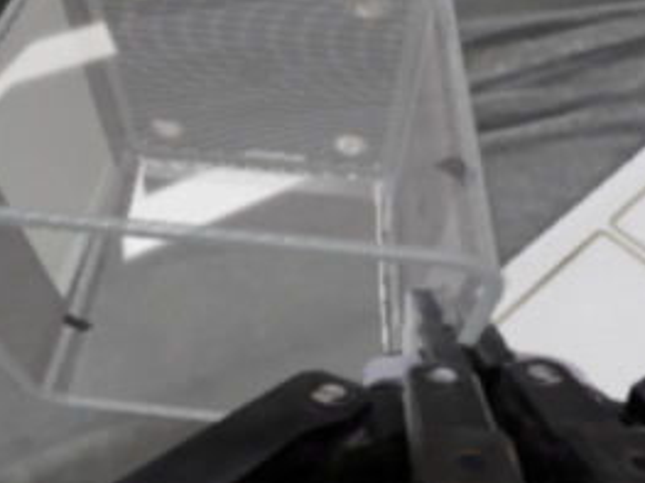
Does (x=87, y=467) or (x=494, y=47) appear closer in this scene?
(x=87, y=467)

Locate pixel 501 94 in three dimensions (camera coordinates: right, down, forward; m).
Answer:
(0.078, -0.064, 0.347)

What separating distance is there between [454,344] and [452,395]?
2.4 cm

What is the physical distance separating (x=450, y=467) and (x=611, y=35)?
0.34m

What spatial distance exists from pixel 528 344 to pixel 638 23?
0.650 ft

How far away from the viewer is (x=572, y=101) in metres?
0.35

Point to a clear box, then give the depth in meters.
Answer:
[180, 268], 0.215 meters

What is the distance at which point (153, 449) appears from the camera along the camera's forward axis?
0.24 meters

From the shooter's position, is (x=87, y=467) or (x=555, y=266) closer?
(x=87, y=467)

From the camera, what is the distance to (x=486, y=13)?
379mm

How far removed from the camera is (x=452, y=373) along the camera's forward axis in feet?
0.40

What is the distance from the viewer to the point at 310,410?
11.2 centimetres

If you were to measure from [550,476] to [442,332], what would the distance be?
43 millimetres

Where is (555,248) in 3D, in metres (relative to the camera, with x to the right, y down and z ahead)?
(0.087, 0.003, 0.299)

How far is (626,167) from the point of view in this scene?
12.91 inches

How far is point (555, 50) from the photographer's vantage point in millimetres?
372

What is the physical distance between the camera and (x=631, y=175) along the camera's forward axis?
326 mm

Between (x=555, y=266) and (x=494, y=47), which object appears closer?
(x=555, y=266)
